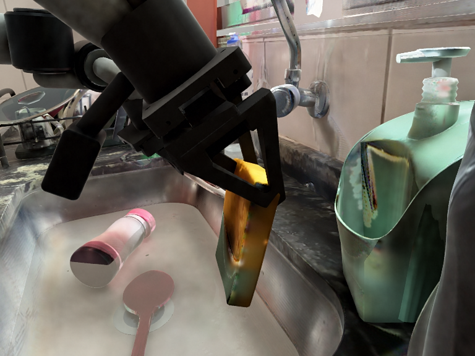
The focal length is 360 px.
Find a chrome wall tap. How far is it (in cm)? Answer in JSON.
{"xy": [318, 94], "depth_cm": 50.5}
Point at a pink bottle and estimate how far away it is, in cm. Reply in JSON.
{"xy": [115, 241], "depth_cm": 57.6}
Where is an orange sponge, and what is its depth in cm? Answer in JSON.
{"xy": [242, 241], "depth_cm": 24.6}
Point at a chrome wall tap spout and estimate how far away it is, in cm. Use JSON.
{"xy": [281, 13], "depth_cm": 44.2}
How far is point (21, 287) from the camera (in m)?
0.485
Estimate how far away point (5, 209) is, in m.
0.528
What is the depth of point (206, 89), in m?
0.280
